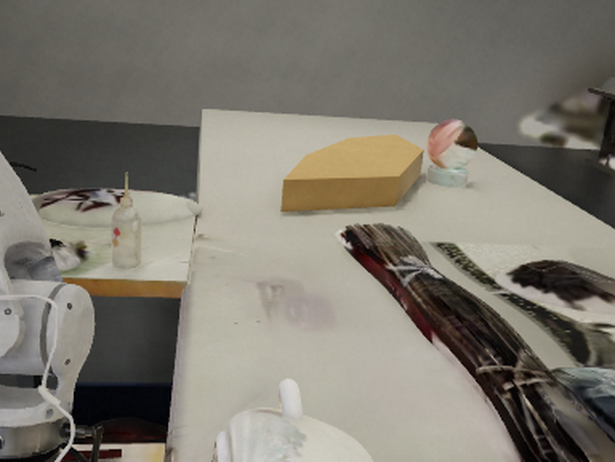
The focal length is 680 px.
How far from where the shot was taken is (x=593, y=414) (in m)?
0.971

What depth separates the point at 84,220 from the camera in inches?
63.67

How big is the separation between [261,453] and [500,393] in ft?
2.214

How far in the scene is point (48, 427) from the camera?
21.07 inches

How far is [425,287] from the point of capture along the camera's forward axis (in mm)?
1334

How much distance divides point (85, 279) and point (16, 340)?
87.2cm

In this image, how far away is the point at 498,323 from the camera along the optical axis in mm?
1224

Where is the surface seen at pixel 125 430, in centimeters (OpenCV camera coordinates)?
(-51.5, 56.5, 192.6)

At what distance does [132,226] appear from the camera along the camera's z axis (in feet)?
4.529

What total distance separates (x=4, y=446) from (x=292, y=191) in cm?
139.7

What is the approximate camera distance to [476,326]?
1.192m

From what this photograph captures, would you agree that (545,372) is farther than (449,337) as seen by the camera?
No

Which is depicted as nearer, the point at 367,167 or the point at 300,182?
the point at 300,182

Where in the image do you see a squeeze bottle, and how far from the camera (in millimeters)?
(127, 228), 1377 millimeters

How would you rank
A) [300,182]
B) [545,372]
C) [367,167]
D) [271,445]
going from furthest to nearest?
[367,167] > [300,182] > [545,372] > [271,445]

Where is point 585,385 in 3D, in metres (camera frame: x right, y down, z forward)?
(0.419, 0.233, 1.031)

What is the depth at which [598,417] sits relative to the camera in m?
0.965

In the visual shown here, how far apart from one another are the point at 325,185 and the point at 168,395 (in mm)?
769
